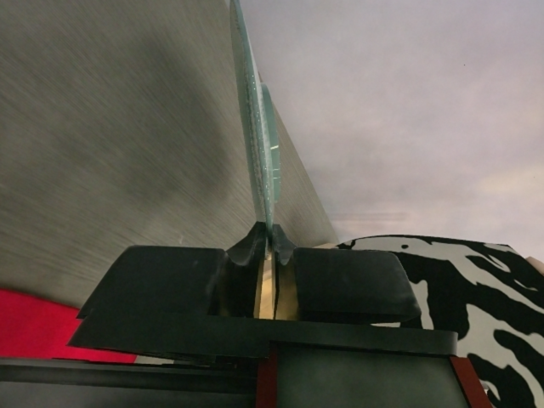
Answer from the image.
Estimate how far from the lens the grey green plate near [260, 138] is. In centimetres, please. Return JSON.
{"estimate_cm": 9.5}
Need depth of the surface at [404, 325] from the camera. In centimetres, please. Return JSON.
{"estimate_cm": 30.5}
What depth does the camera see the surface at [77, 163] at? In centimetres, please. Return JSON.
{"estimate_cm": 18.6}
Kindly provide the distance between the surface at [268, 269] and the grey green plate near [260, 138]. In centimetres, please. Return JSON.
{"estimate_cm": 29.5}
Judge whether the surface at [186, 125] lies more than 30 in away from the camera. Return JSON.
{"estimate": false}
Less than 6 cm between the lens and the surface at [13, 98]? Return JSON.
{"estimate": false}
